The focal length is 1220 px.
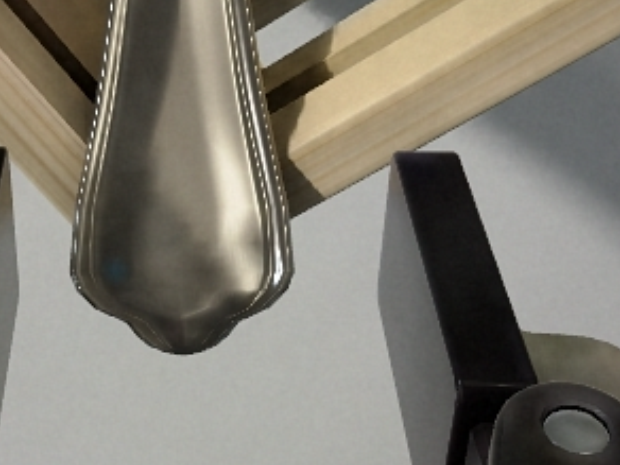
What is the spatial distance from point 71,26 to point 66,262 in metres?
0.18

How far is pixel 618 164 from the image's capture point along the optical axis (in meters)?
0.33

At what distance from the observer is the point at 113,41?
0.480 ft

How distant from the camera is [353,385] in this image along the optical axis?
1.196 feet

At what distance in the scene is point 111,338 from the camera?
34.9cm

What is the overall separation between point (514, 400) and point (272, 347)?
0.26 metres

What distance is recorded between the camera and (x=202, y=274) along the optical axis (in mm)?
142

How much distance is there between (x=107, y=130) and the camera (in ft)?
0.48

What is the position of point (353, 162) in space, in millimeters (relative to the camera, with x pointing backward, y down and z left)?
(-150, -9, -5)

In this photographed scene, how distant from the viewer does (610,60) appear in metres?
0.31

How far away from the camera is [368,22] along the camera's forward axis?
160 mm

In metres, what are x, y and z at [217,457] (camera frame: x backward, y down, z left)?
(-0.379, 0.069, 0.029)

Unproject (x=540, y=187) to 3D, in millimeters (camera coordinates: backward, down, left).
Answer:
(-328, -12, -60)

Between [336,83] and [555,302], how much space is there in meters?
0.21

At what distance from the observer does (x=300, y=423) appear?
372 millimetres

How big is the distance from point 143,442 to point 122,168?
242mm

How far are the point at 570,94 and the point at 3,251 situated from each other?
0.21 m
